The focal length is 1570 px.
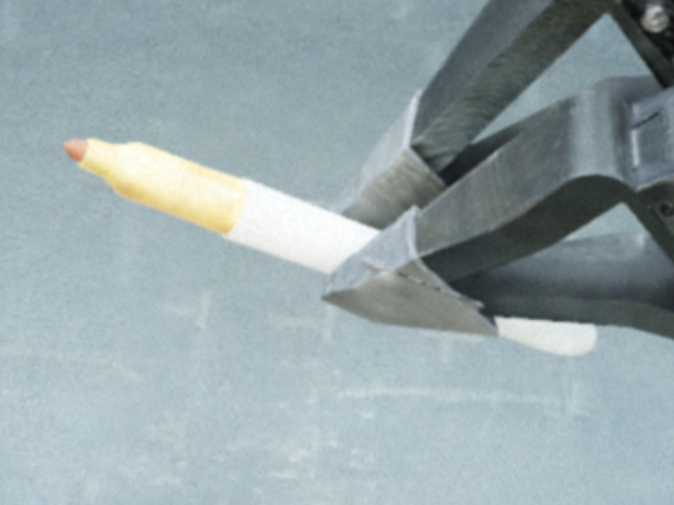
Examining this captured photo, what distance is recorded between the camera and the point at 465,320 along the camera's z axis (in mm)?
299

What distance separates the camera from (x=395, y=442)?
1.620 feet

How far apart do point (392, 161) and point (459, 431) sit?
0.207 meters

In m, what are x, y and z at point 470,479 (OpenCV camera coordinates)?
(0.041, 0.070, 0.487)

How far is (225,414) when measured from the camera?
496 mm

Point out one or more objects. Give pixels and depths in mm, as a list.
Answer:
- white pen (307, 234): 307 mm

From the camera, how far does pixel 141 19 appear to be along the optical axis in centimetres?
61.1

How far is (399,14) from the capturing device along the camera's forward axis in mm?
623

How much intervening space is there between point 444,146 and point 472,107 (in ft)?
0.038

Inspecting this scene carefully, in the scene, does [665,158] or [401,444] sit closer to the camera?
[665,158]

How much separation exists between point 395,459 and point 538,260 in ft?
0.680

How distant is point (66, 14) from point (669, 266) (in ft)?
1.240

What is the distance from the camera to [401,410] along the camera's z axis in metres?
0.502

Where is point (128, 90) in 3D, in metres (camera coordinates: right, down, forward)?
(-0.078, -0.061, 0.585)

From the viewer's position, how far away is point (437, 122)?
0.301 metres

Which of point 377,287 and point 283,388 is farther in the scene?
point 283,388

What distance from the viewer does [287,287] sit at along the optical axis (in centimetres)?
53.1
